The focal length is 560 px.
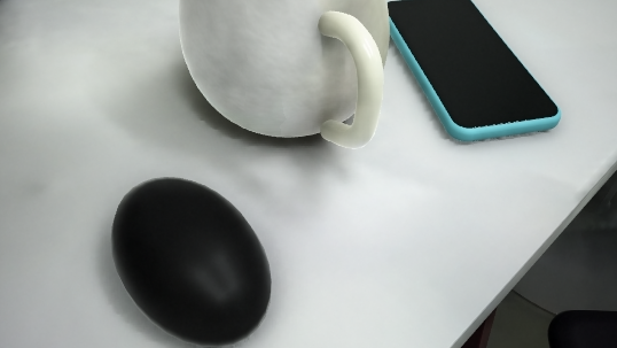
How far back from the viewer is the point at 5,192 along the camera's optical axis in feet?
0.937

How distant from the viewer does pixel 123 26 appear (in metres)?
0.391

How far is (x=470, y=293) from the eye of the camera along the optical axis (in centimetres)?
25.3

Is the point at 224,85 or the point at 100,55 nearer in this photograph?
the point at 224,85

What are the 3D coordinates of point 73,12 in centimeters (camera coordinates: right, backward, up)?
(-16.6, -40.2, 11.5)

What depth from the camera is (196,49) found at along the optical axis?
0.277 m

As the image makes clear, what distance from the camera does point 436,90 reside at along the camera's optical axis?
1.107 feet

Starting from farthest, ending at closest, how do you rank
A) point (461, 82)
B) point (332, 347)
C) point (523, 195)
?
point (461, 82) > point (523, 195) > point (332, 347)

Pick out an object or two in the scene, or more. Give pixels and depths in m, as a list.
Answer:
- phone [453, 61]: 0.358 m
- computer mouse [173, 261]: 0.225 m

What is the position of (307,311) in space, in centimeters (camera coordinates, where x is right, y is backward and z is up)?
(0.0, -24.4, -6.0)

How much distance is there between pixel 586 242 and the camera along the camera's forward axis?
116.3cm

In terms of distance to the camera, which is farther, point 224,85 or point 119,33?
point 119,33

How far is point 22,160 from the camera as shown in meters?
0.301

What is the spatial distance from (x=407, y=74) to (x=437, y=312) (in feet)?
0.567

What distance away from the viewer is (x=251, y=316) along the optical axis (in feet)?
0.744

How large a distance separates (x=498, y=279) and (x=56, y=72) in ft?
0.938

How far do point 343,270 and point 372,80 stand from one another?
0.290ft

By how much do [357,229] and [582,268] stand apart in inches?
40.03
